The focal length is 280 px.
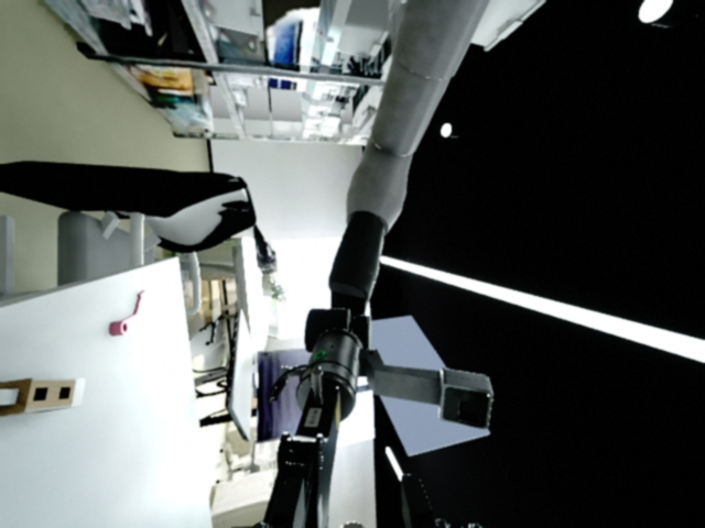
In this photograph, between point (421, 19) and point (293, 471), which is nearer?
point (293, 471)

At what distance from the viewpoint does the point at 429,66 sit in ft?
1.112

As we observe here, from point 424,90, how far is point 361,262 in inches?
9.50

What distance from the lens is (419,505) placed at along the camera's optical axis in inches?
3.96

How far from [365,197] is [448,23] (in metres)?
0.215

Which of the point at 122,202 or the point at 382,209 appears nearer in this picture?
the point at 382,209

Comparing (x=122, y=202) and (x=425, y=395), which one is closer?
(x=425, y=395)

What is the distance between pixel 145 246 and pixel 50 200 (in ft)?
1.404

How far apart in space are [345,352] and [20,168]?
2.880ft

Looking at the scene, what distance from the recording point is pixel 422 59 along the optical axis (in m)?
0.335

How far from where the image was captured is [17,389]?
24.0 centimetres

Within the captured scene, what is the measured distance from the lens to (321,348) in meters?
0.298

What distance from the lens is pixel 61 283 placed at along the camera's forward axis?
724 mm

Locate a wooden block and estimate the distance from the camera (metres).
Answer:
(11, 400), 0.235 metres

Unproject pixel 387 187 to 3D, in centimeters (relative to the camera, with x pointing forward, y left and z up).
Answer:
(42.3, -5.3, 11.6)

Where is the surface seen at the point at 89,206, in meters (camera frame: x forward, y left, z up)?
(0.718, 0.679, 0.149)

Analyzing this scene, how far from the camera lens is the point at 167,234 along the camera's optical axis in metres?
1.125

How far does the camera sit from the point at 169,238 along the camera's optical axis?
1153mm
